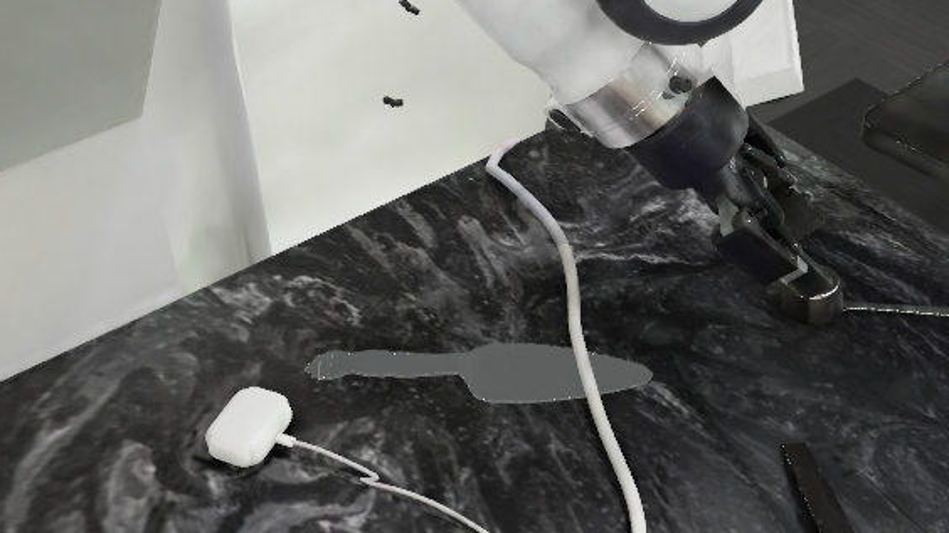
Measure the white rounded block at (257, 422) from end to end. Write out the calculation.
True size ≈ 5.9 cm
Opposite edges: (208, 447), (289, 407)
Size in the image = √((289 − 208)² + (447 − 407)²) = 90 px
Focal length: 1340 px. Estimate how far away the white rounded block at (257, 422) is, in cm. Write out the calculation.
Depth = focal length × true size ÷ size in the image = 1340 × 5.9 ÷ 90 = 87.8 cm
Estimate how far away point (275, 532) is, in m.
0.836
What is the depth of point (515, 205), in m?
1.076
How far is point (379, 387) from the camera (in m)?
0.928
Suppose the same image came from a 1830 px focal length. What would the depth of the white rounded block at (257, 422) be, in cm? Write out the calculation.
Depth = focal length × true size ÷ size in the image = 1830 × 5.9 ÷ 90 = 120.0 cm
